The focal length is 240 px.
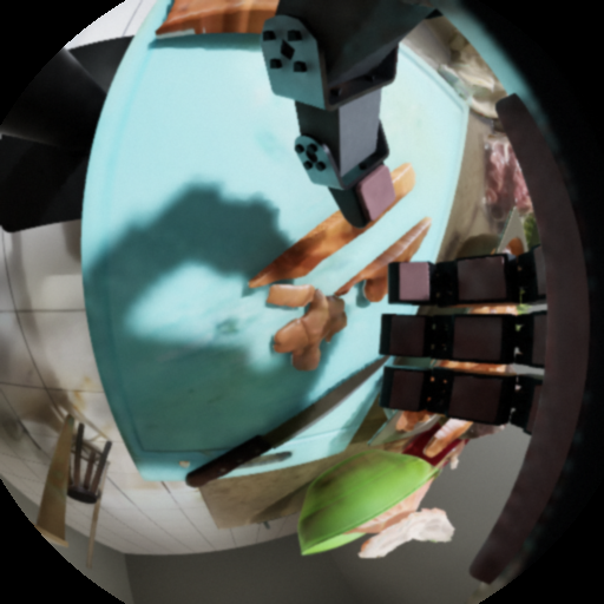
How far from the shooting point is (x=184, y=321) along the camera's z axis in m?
0.151

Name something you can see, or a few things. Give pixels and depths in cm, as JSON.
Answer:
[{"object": "green plastic bowl", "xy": [353, 496], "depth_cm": 27.8}, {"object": "stool", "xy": [77, 453], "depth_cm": 81.3}, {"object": "chicken slice", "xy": [316, 240], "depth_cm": 14.6}, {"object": "brown handled knife", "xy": [232, 460], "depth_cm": 21.6}]

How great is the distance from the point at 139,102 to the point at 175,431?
10.37 inches

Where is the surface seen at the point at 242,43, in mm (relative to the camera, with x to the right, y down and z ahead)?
(-37, -161, 83)

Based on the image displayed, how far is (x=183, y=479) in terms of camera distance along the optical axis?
226mm

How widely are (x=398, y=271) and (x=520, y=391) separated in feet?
0.349

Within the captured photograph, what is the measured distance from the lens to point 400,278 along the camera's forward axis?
137mm

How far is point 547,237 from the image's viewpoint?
1.0 centimetres

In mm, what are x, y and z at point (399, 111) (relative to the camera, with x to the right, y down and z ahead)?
(80, -156, 142)

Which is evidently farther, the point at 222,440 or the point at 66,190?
the point at 66,190

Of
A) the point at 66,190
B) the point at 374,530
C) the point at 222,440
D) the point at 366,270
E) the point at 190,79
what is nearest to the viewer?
the point at 190,79

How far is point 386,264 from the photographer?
18.0cm

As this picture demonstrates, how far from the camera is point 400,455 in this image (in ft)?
1.179

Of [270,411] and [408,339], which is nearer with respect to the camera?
[408,339]

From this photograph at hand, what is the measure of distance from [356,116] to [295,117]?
0.080 metres

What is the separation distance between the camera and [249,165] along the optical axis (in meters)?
0.126

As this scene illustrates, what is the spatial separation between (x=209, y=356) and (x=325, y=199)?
14.2 cm

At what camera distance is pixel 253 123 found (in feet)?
0.376
